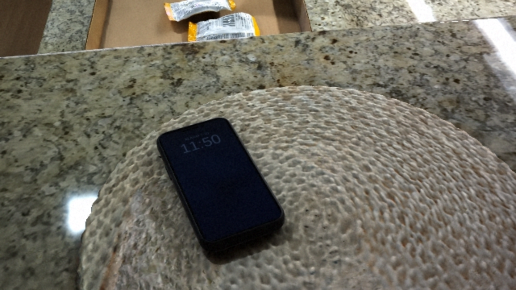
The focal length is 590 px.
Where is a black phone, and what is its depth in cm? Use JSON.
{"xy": [193, 153], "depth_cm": 53.3}
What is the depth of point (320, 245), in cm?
47.0
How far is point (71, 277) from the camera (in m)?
0.459
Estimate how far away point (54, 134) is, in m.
0.583
